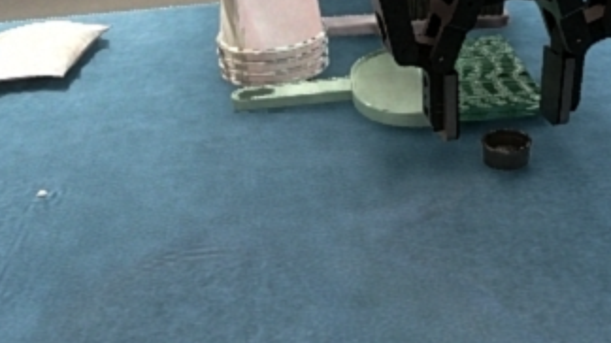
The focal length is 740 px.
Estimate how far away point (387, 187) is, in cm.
37.7
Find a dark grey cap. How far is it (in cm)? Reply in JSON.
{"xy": [519, 153], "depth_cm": 37.6}
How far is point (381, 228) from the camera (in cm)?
34.5
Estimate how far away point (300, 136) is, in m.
0.437
